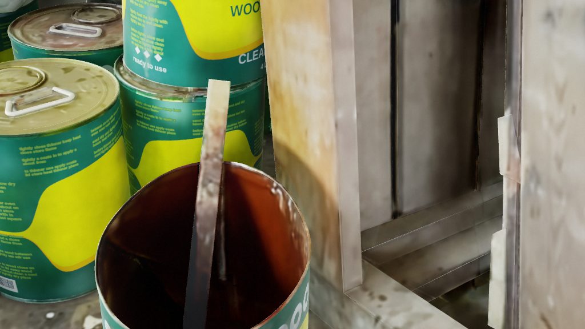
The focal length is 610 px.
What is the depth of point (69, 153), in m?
0.557
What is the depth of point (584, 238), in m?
0.438
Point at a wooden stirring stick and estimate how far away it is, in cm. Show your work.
Location: (198, 242)
Edge pixels: (195, 203), (218, 206)
Apparent size = √((218 − 195)² + (206 − 203)²) = 23 px
Real size ≈ 1.8 cm
Distance from the camera = focal length × real size / apparent size = 610 × 1.8 / 23 = 47.7 cm
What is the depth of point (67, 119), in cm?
55.9
